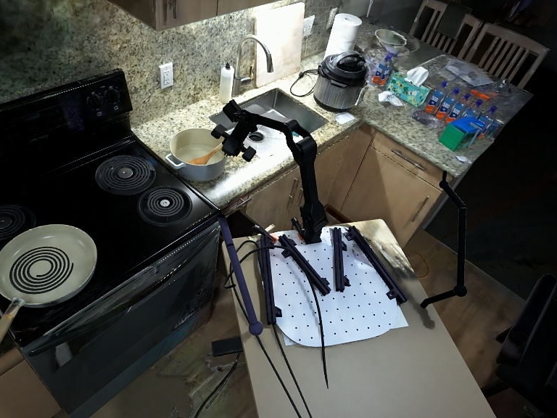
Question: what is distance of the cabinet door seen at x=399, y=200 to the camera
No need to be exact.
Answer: 236 cm

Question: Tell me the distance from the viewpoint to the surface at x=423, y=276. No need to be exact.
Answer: 264 cm

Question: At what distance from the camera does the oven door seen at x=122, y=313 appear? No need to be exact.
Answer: 137 cm

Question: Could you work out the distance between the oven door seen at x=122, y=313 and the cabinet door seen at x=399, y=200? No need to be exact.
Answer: 164 cm

